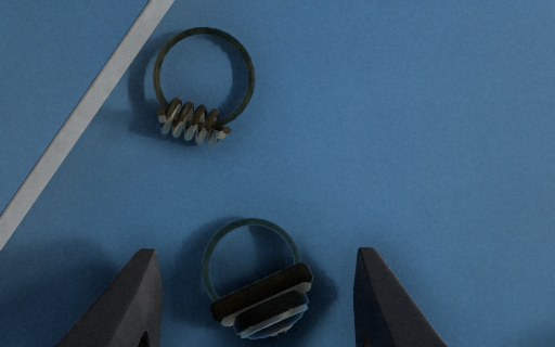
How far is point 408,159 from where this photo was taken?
0.133 m

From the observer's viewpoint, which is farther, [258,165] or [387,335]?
[258,165]

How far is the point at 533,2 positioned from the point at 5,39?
3.90 inches

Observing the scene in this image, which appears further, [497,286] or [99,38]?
[497,286]

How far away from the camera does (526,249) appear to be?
0.134m

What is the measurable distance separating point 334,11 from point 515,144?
45mm

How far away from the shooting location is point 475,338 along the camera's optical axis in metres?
0.136

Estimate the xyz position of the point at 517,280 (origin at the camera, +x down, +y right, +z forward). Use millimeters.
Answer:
(22, 49, 135)

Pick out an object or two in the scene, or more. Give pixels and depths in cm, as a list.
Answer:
- dark ring (269, 311): 12.1 cm

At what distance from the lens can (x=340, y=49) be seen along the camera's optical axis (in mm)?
131

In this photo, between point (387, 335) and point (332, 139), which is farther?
point (332, 139)

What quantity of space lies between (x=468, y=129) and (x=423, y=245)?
0.025m

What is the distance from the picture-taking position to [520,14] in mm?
130

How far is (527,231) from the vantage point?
0.439ft

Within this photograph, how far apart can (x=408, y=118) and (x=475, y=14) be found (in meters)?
0.024

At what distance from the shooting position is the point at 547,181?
0.436ft

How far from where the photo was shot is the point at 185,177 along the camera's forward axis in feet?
0.436

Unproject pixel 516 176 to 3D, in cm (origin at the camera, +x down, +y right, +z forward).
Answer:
(0.1, 4.8, 13.3)
